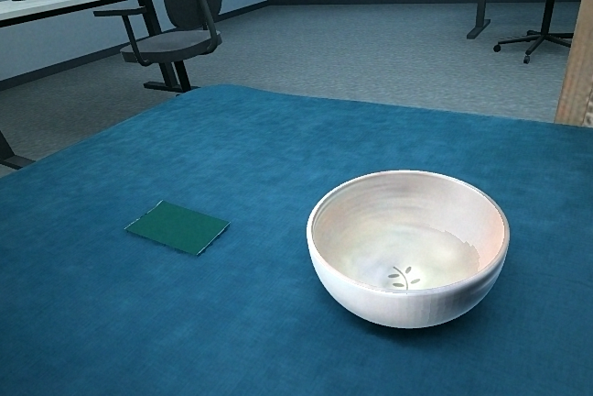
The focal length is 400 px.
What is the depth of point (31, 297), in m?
0.29
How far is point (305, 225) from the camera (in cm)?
33.4
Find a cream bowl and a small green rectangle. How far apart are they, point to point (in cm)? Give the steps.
Cream bowl: at (371, 243), depth ≈ 28.8 cm
Small green rectangle: at (161, 218), depth ≈ 35.8 cm
Gap across the image ≈ 18.2 cm
Depth gap = 35.8 − 28.8 = 7.0 cm
Total distance = √(gap across the image² + depth gap²) = √(18.2² + 7.0²) = 19.5 cm
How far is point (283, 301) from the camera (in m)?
0.27
